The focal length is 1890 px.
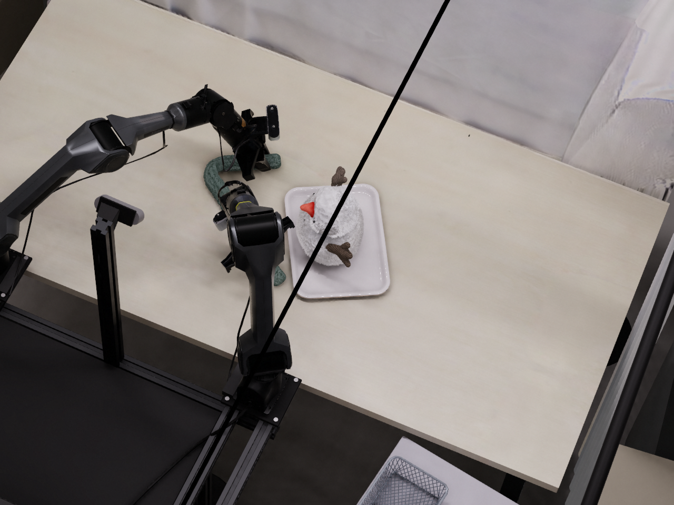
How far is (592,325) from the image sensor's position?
3830 millimetres

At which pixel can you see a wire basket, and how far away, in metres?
[366,495], 3.597 metres

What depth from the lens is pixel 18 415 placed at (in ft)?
11.978

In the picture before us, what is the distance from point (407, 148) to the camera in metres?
4.013

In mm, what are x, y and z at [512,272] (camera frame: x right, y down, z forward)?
(361, 42, 3879)

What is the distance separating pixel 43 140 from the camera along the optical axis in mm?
3967

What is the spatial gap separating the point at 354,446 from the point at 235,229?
123.3 centimetres

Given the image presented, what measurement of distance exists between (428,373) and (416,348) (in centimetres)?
6.0

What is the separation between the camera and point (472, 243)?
12.819ft

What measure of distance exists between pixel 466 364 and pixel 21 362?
88.1 cm

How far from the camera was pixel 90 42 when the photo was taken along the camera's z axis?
13.444 feet

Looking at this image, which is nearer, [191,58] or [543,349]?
[543,349]

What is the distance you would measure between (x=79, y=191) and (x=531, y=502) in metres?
1.326

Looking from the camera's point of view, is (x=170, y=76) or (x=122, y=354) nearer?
(x=122, y=354)

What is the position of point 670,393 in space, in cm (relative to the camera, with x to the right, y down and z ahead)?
(67.1, 28.4, 379.4)

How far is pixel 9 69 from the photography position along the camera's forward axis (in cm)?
405.0

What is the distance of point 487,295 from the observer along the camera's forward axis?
3.849 meters
